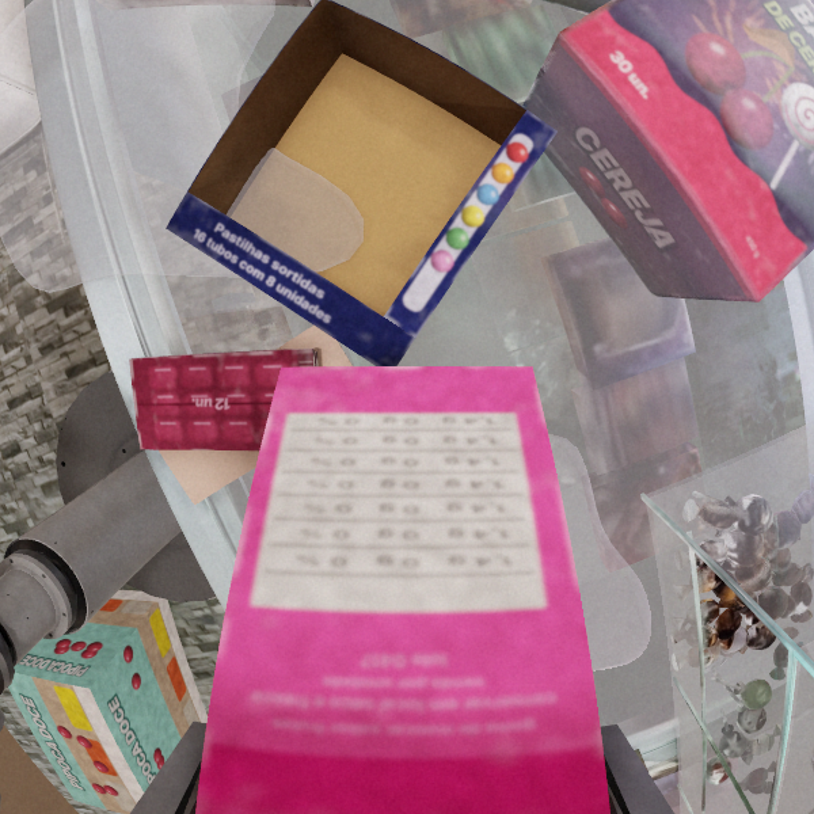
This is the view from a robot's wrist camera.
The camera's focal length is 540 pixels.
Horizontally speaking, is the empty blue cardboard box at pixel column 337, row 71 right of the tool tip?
no
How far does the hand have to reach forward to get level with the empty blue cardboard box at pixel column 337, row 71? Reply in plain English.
19.6 centimeters ahead.
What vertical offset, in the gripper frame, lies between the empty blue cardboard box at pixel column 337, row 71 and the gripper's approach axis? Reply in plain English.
Offset is 21.4 centimeters up.
